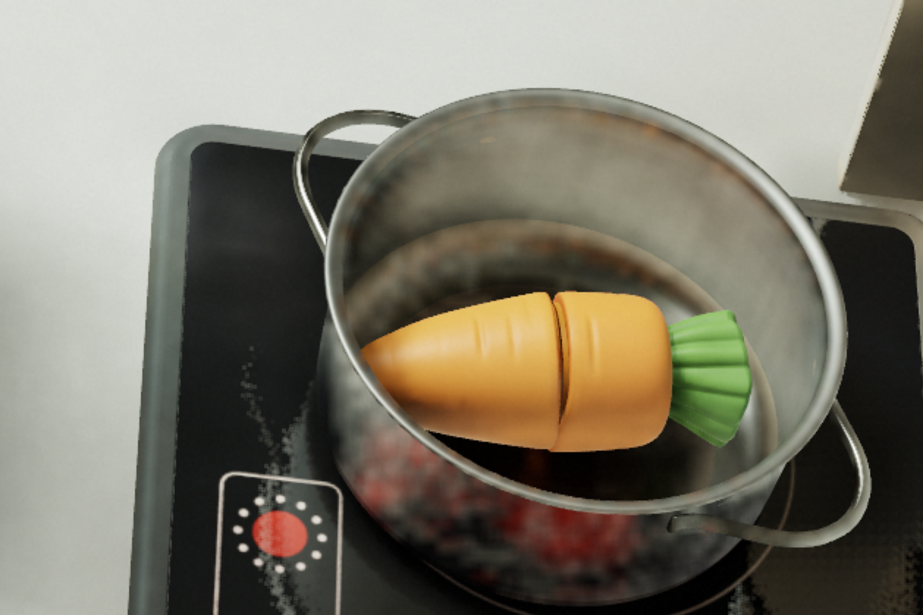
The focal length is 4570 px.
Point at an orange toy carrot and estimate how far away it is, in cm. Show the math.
Pixel: (440, 379)
Edge pixels: (454, 311), (481, 440)
Size in the image = √((481 − 454)² + (440 − 311)²) = 132 px
Real size ≈ 3.0 cm
Distance = focal length × real size / size in the image = 4570 × 3.0 / 132 = 103.9 cm
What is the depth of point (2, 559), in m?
1.04
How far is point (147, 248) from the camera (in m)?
1.10
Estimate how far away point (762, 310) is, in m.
1.09
